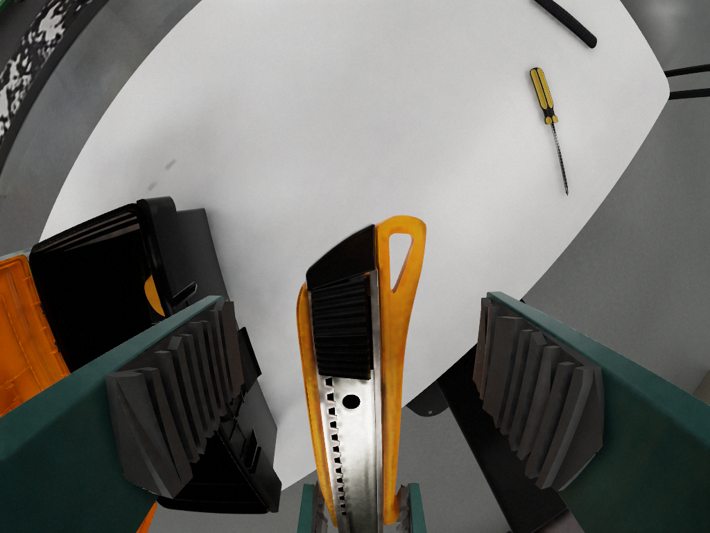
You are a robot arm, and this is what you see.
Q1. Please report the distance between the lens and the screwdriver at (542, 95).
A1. It's about 32.2 cm away.

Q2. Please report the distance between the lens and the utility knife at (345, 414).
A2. It's about 9.2 cm away.

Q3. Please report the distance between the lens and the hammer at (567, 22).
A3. It's about 29.2 cm away.

